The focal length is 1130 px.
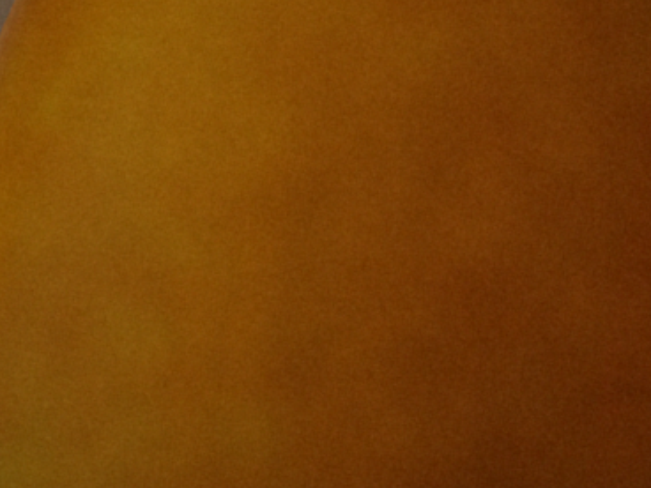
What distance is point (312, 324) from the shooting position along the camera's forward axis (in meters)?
0.050

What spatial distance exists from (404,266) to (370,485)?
0.010m

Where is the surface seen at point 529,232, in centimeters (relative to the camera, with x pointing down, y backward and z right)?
(-0.1, -5.1, 0.9)

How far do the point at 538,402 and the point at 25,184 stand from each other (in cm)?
2.5

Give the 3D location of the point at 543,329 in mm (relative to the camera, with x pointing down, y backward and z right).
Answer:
(4, -52, 10)

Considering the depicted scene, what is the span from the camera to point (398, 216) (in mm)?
50

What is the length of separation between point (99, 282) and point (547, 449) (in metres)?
0.022

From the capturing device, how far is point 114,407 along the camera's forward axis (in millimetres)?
50

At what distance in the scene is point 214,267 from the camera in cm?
4.9

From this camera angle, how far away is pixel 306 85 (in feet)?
0.160

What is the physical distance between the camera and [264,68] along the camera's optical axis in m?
0.049

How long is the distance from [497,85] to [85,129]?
0.018m

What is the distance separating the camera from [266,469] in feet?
0.166

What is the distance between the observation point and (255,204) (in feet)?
0.161

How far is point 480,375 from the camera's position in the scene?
52 mm

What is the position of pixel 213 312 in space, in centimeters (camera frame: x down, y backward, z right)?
(0.3, -5.0, -0.5)
